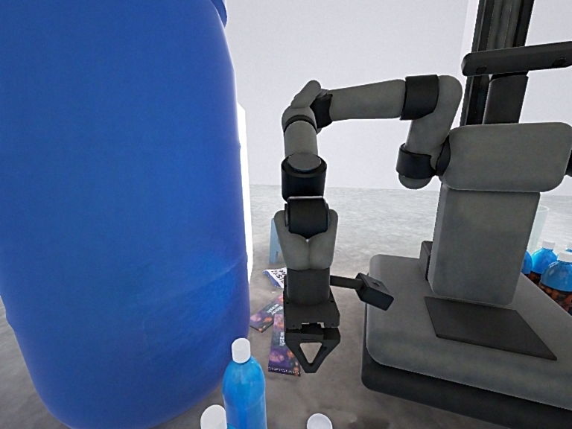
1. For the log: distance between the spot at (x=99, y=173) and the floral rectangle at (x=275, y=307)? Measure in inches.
29.2
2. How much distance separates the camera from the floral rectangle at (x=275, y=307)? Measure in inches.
36.8
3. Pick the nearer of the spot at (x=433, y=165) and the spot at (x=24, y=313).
spot at (x=24, y=313)
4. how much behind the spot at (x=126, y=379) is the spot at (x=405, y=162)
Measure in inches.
5.2
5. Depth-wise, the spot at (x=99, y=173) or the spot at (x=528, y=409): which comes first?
spot at (x=99, y=173)
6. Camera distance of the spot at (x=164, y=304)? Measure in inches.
18.0
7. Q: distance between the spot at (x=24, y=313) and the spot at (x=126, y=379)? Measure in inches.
8.2
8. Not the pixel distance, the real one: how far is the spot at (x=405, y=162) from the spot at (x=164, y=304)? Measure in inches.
23.6
